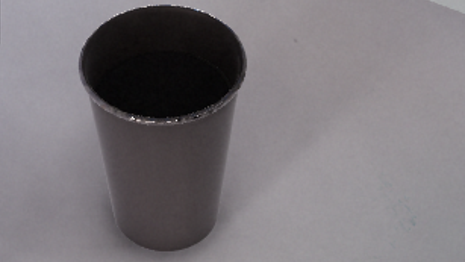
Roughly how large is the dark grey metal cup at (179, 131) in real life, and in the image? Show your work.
Actual size ~ 13.9 cm
Endpoints: (148, 6), (205, 237)
Apparent size = sqrt((205 - 148)**2 + (237 - 6)**2) = 238 px
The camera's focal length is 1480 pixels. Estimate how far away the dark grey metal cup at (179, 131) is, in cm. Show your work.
Depth = focal length * actual size / apparent size = 1480 * 13.9 / 238 = 86.4 cm
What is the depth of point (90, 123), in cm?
92.5
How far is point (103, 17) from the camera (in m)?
0.992
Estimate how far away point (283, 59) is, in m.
0.951
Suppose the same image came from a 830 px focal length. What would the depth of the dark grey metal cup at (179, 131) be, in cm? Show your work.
Depth = focal length * actual size / apparent size = 830 * 13.9 / 238 = 48.5 cm
